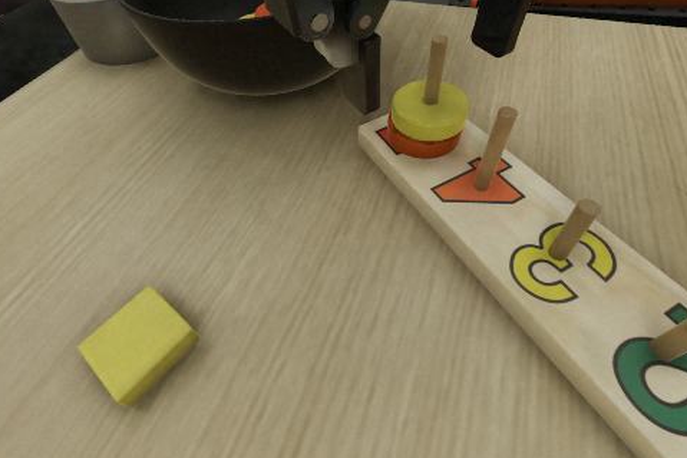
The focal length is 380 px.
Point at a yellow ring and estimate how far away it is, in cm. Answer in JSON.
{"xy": [433, 125], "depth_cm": 17.0}
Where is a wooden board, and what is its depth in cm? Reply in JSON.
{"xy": [547, 260], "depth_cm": 14.6}
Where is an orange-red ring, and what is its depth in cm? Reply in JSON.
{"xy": [408, 148], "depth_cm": 18.3}
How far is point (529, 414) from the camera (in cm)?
12.4
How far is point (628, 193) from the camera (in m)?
0.18
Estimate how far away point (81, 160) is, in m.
0.22
